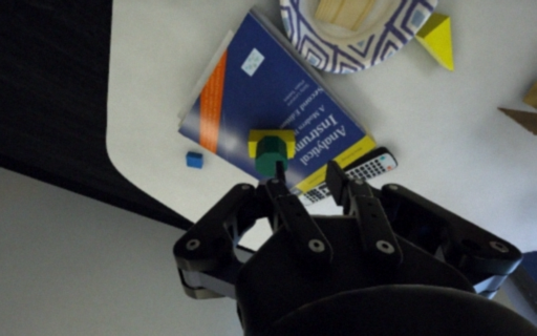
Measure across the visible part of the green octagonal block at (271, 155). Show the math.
True size ≈ 5.1 cm
Edge pixels: (271, 135), (271, 176)
Apparent size = 176 - 135 = 41 px
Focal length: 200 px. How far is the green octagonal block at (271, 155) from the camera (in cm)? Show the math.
Depth = focal length × true size / apparent size = 200 × 5.1 / 41 = 24.9 cm
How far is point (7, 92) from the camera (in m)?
1.175
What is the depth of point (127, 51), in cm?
26.5
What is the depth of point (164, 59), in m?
0.269
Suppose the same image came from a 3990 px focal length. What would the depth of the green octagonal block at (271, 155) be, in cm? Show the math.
Depth = focal length × true size / apparent size = 3990 × 5.1 / 41 = 496.3 cm
